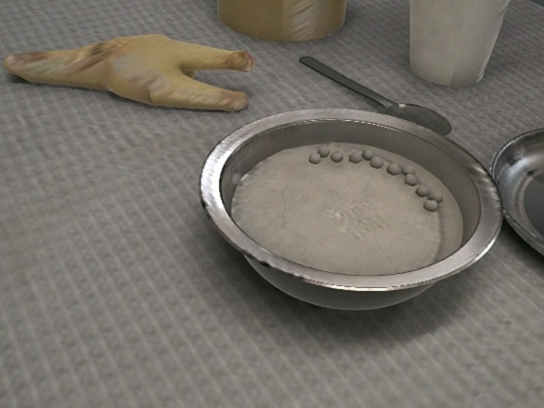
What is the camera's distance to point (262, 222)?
13.11 inches

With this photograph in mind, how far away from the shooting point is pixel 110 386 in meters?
0.29

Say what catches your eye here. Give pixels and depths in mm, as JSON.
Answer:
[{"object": "grey spoon", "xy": [416, 110], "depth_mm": 455}, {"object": "metal bowl", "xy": [260, 141], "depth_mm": 368}]

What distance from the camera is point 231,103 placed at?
17.60 inches

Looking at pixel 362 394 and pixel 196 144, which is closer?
pixel 362 394

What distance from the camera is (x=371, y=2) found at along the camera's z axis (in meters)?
0.60

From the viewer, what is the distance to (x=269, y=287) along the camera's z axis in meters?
0.33

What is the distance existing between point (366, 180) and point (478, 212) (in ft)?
0.20

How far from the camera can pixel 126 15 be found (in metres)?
0.56

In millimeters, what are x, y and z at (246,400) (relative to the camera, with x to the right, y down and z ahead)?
(-10, 77, 284)

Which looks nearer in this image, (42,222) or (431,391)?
(431,391)

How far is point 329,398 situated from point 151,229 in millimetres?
129

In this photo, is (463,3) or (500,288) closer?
(500,288)

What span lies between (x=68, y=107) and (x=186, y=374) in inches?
8.66

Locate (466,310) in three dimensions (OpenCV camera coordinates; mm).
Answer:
(88, 48, 328)

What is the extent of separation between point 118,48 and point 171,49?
1.28 inches

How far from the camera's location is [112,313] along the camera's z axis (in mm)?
318

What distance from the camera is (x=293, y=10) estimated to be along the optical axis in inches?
20.43
